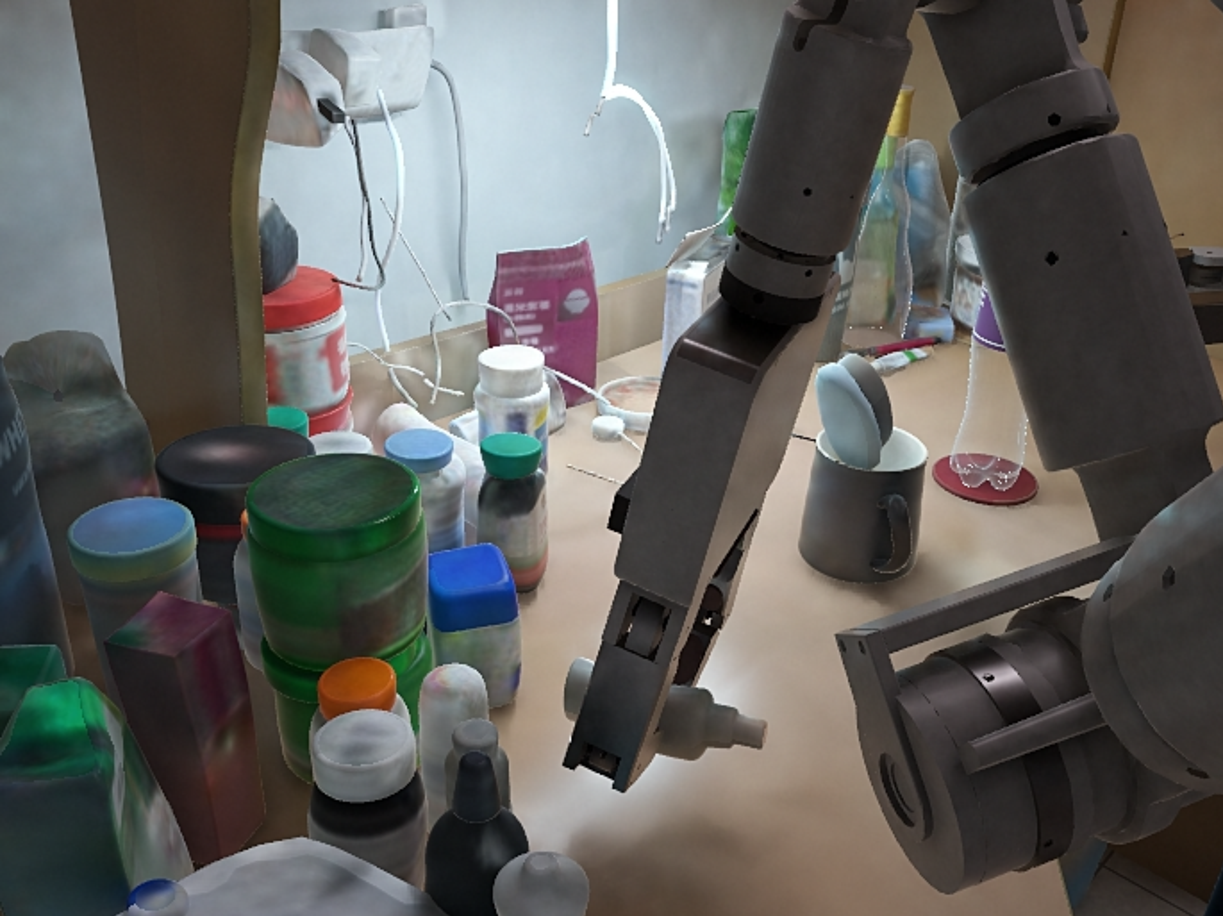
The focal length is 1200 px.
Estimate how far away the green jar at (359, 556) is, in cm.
63.4
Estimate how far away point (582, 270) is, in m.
1.137
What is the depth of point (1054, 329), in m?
0.464
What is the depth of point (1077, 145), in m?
0.455
